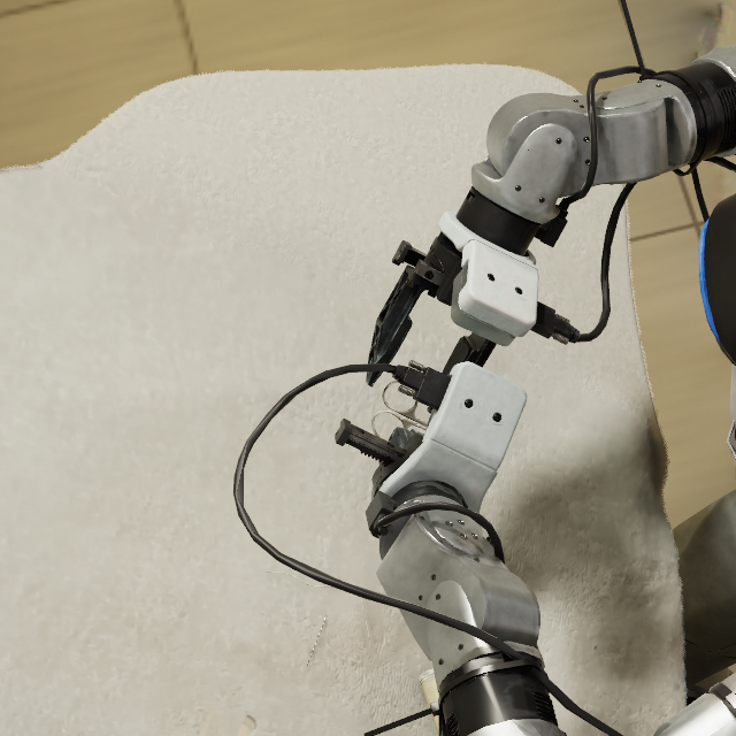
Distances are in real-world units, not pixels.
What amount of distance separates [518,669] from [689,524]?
0.539 meters

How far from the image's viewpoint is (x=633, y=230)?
2946 mm

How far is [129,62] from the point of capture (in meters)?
3.091

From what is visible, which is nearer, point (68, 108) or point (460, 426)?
point (460, 426)

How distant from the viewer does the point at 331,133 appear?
204.4cm

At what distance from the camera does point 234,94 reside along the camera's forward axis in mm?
2055

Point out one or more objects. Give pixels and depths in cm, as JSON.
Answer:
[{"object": "small silver scissors", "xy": [415, 419], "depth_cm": 184.6}]

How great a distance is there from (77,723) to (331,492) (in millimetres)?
227

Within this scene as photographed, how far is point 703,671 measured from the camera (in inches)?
86.27

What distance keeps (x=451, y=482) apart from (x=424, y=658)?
0.228m

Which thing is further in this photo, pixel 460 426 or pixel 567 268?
pixel 567 268

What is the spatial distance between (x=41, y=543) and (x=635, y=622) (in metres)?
0.397

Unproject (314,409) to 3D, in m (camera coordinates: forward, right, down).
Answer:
(1.976, -0.036, 0.028)

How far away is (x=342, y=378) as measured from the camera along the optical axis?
1980mm

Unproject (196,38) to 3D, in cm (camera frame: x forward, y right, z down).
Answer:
(309.9, -18.1, -34.8)

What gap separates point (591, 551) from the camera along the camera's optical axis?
1922 millimetres

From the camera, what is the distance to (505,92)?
205.3cm
